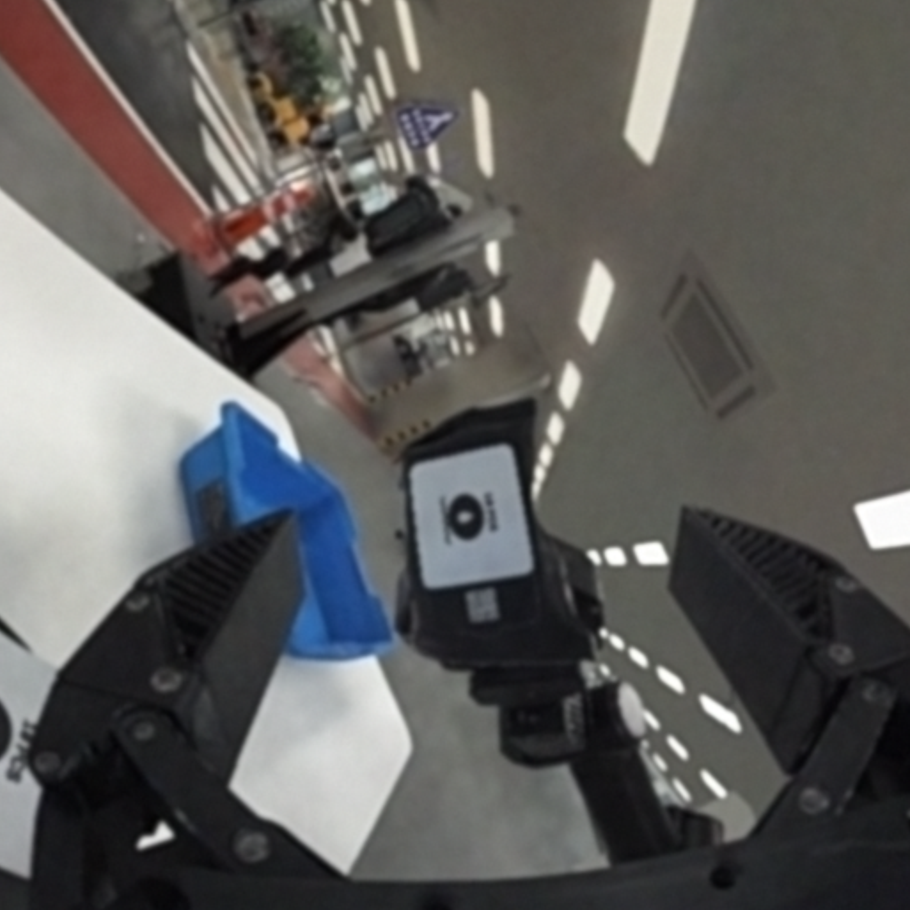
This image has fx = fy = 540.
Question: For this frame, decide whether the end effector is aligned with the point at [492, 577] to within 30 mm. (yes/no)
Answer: No.

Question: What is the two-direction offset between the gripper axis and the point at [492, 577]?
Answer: 10 mm right and 71 mm down.

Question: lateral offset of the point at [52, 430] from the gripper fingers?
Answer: 282 mm left.

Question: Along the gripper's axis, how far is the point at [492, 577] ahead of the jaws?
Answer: 79 mm.

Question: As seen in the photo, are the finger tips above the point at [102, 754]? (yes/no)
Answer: Yes.

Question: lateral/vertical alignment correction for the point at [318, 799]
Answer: 131 mm left and 384 mm down.

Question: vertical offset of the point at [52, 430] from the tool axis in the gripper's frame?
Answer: 25 mm down.

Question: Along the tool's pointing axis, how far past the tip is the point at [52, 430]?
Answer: 148 mm.

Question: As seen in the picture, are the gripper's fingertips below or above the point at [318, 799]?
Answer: Above.

